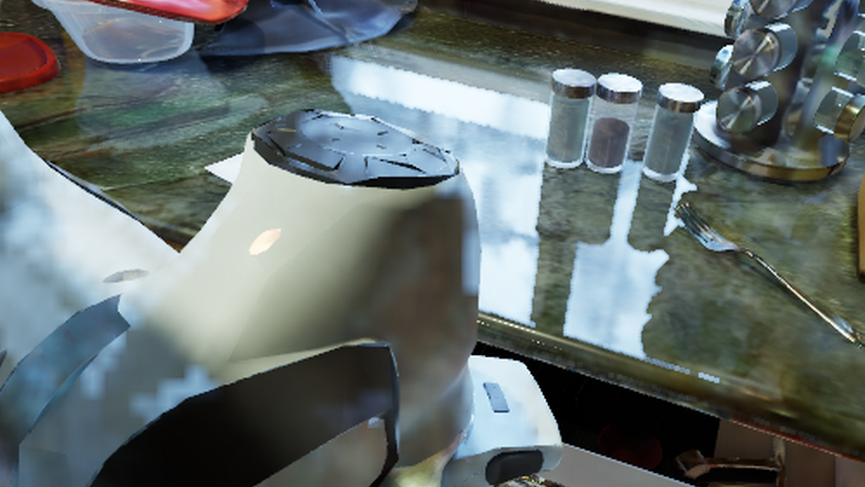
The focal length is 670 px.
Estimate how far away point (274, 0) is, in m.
0.923
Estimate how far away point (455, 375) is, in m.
0.268
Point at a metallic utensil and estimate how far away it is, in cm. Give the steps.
Pixel: (690, 474)
Endpoints: (671, 467), (781, 467)
Span in the image = 781 − 671 = 110 px
Real span ≈ 10.0 cm
Depth = focal length × real span / span in the image = 670 × 10.0 / 110 = 60.9 cm
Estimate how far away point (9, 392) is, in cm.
18.5
